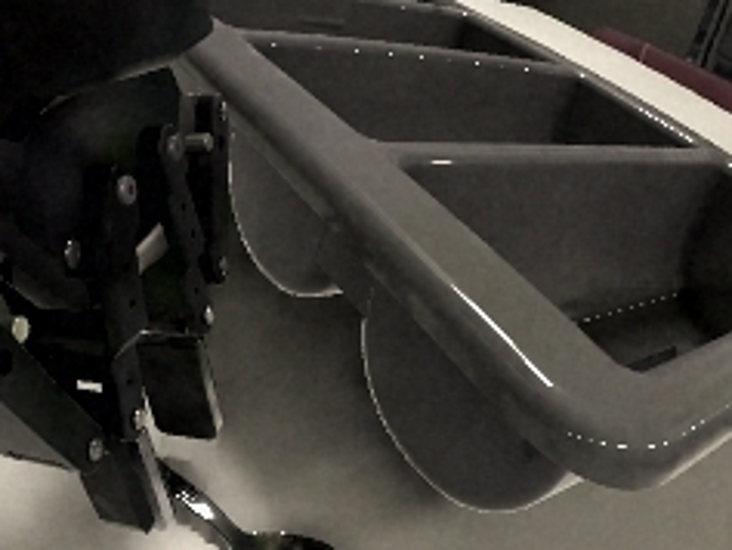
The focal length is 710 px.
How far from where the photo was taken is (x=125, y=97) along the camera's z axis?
15.7cm

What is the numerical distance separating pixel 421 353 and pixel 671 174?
8.21 inches

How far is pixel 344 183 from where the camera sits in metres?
0.21

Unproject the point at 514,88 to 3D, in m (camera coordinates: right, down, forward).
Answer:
(0.096, -0.118, 0.437)

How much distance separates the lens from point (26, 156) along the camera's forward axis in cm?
12.2

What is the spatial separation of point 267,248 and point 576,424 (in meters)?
0.20

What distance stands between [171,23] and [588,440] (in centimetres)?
12.3

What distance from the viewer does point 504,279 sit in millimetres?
189

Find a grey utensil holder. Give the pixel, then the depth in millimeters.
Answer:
(471, 261), 192 millimeters

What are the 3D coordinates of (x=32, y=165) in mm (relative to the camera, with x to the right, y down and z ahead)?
(-64, -21, 124)

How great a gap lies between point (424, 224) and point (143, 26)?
0.10 m

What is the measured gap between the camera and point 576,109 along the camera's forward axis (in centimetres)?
46.9

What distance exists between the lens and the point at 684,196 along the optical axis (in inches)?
15.09

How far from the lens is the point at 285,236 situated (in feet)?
0.99

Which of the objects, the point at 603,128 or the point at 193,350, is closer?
the point at 193,350

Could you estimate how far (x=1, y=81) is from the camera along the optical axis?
11.1 cm

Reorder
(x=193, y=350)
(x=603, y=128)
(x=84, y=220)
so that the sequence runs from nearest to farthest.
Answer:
(x=84, y=220)
(x=193, y=350)
(x=603, y=128)

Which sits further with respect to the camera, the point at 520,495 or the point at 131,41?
the point at 520,495
